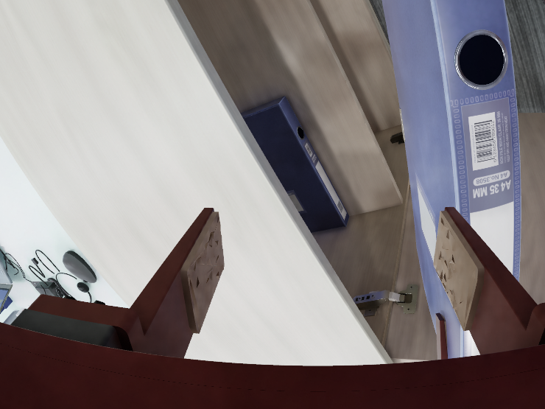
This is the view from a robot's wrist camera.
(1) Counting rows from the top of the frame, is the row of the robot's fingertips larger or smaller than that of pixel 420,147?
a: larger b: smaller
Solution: a
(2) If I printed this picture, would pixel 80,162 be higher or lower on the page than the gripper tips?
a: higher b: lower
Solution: a
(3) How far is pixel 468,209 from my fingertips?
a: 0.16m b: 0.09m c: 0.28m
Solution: b
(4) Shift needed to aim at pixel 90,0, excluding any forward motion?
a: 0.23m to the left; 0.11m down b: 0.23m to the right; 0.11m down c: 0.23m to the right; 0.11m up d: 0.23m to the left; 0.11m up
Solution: d
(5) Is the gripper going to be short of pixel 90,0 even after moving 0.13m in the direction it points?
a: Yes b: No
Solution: a
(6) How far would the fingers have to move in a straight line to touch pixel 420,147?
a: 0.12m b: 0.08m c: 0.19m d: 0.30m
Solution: c
